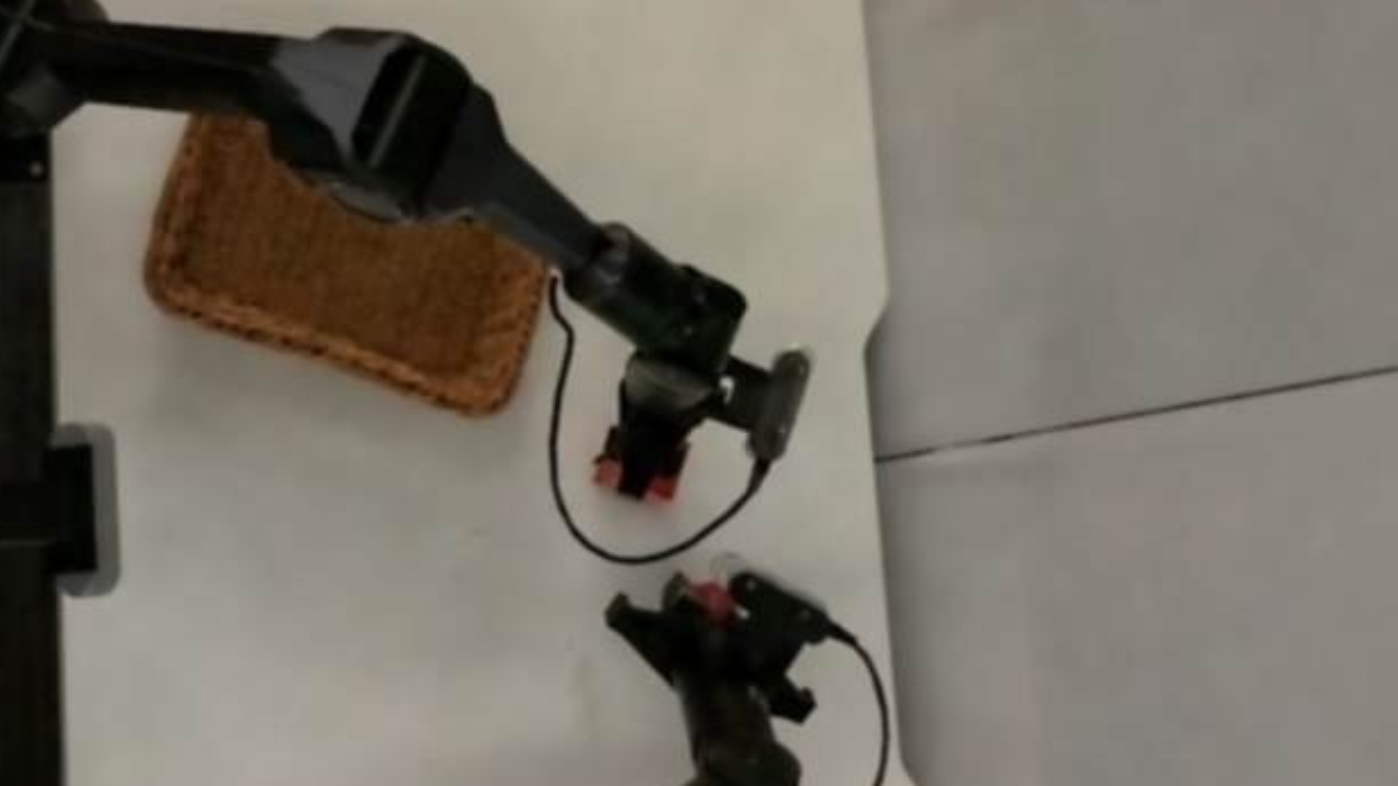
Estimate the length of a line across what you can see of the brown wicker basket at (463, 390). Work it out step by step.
Actual size ≈ 29.6 cm
Edge pixels: (158, 201), (536, 329)
Apparent size = √((536 - 158)² + (329 - 201)²) = 399 px
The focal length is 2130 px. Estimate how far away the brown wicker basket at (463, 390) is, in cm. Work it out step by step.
Distance = focal length × actual size / apparent size = 2130 × 29.6 / 399 = 158.0 cm
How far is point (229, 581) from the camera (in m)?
1.55
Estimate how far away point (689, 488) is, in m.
1.70
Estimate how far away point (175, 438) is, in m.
1.55
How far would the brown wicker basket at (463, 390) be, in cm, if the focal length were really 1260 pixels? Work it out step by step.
Distance = focal length × actual size / apparent size = 1260 × 29.6 / 399 = 93.5 cm
